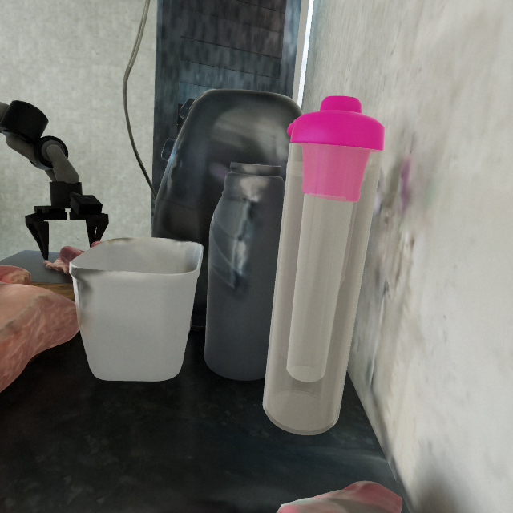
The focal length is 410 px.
Query: How long is the bottle located at column 324, row 187, as best you can tell? Roughly is fine. Tell me briefly.
Result: Probably 26 centimetres.
Query: From the camera's point of view, is the white plastic tub located at column 115, row 323 or the bottle located at column 324, row 187 farther away? Tell me briefly.
Result: The white plastic tub.
Query: Looking at the picture, what's the actual width of the bottle located at column 324, row 187? Roughly is fine. Tell me briefly.
Result: 7 centimetres, roughly.
Query: will need to grip the white plastic tub located at column 115, row 323, how wide is it
Roughly is fine. Tell me briefly.
Result: Close to 11 centimetres.
